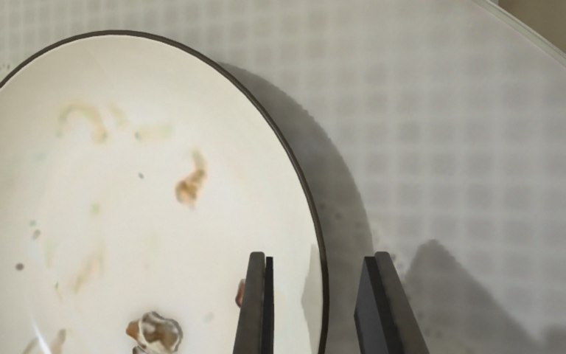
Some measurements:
> Along the approach direction, how far is the food scrap at (x=151, y=337) past the fingertips in mm?
26 mm.
> How far are you from the spot at pixel (x=74, y=195)? Measure from the fingertips. I need it in mm.
148 mm.
> Distance the end effector must still advance to come level with the spot at pixel (x=233, y=337) in mm?
21 mm.
